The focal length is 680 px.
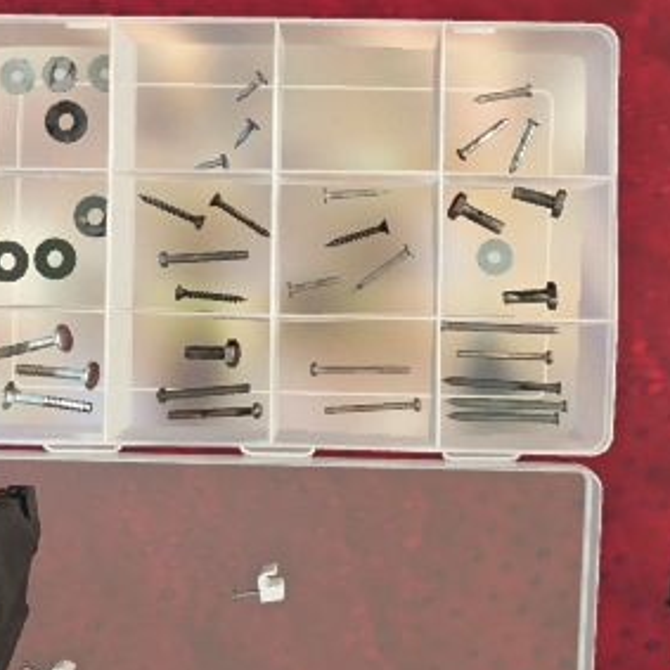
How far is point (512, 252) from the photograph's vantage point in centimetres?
25.8

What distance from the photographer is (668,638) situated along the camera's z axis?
273mm

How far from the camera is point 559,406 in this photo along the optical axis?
0.852 ft

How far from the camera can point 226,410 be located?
0.866 feet

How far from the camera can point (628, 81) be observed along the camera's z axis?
0.26m

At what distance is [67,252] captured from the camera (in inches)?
10.34

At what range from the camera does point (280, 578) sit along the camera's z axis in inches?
10.42

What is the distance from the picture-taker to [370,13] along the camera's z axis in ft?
0.84

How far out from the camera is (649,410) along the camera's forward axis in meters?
0.27
